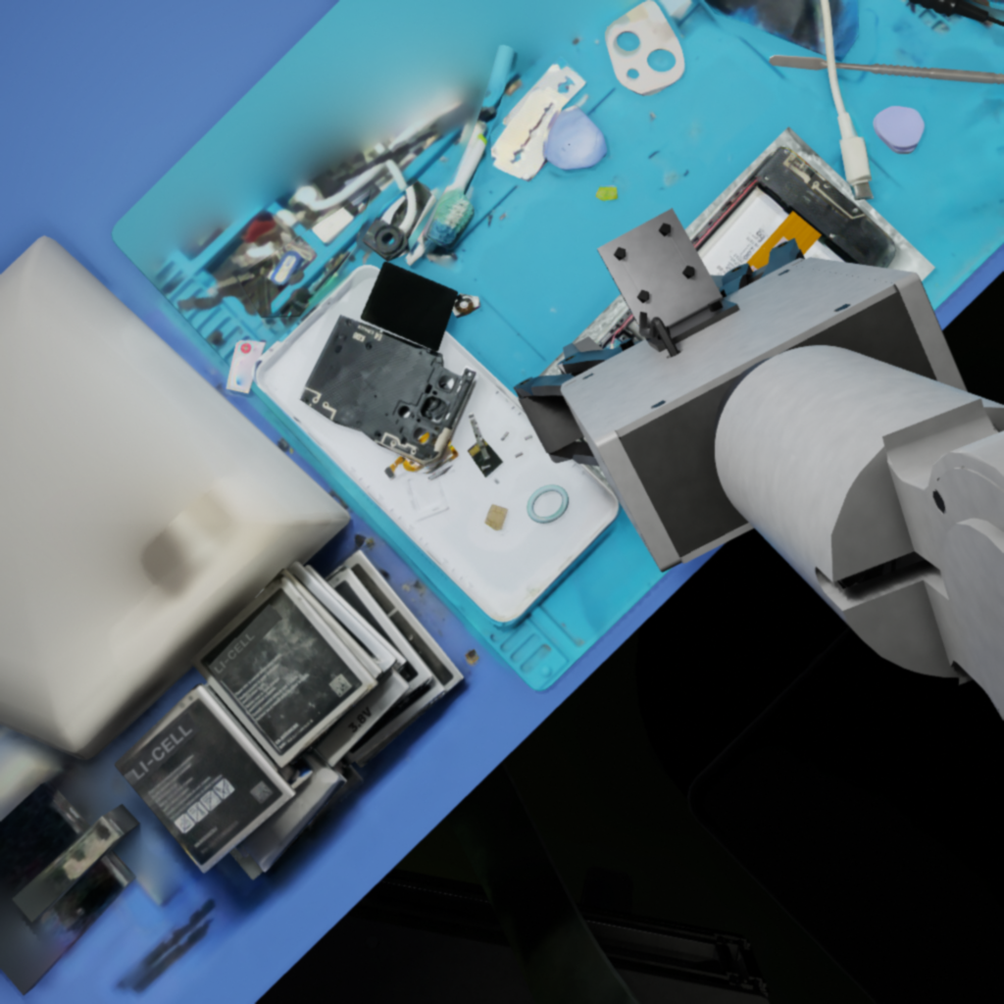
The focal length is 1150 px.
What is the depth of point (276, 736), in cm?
47.6
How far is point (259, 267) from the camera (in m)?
0.538
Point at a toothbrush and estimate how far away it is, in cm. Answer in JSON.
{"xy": [449, 215], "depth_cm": 52.3}
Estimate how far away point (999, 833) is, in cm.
77.2
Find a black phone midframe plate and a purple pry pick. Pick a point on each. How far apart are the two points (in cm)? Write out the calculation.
Black phone midframe plate: pixel (357, 374), depth ~ 52.3 cm
Purple pry pick: pixel (910, 126), depth ~ 51.6 cm
Gap in the image plane ~ 27.2 cm
Depth gap = 52.3 - 51.6 = 0.7 cm
Total distance = sqrt(gap in the image plane**2 + depth gap**2) = sqrt(27.2**2 + 0.7**2) = 27.2 cm
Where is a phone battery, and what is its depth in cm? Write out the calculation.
Position in the image: (201, 799)
Edge pixels: (156, 724), (250, 833)
Size in pixels = sqrt((250 - 156)**2 + (833 - 724)**2) = 144 px
Real size ~ 6.1 cm
Distance = focal length * real size / size in pixels = 1150 * 6.1 / 144 = 48.7 cm
